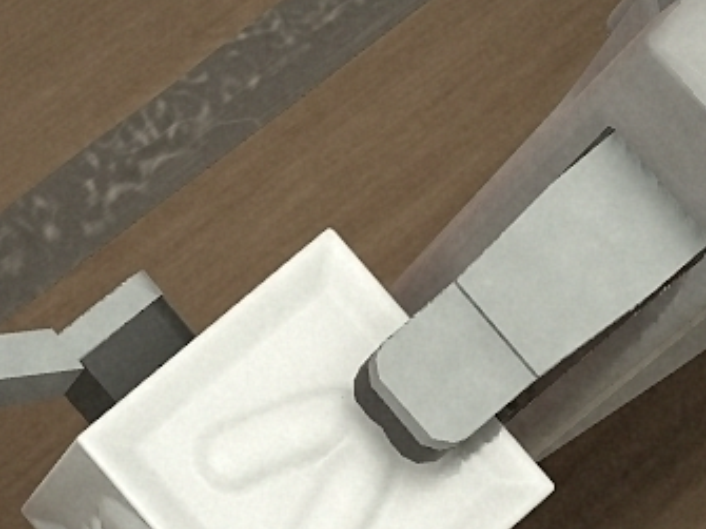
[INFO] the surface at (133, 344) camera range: 67.2 centimetres.
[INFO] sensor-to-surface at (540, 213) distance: 64.2 centimetres.
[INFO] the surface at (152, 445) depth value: 65.6 centimetres.
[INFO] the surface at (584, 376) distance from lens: 70.8 centimetres.
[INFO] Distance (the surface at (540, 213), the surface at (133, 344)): 6.9 centimetres.
